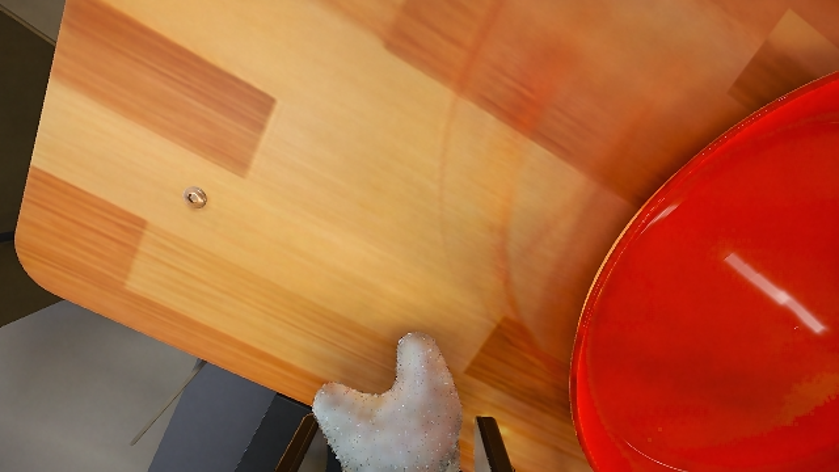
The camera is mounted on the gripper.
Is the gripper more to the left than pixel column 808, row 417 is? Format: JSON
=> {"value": true}
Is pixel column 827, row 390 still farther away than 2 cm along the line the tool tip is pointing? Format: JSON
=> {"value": false}
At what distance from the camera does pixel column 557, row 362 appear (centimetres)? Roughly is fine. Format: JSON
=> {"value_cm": 12}
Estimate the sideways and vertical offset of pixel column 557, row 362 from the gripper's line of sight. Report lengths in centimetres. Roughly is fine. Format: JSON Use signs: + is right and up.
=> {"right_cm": 6, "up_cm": 2}
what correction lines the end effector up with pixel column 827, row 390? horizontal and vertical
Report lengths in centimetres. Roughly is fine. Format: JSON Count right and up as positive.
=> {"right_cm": 17, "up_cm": 1}
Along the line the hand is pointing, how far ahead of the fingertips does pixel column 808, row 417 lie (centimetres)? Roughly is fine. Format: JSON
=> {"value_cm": 1}
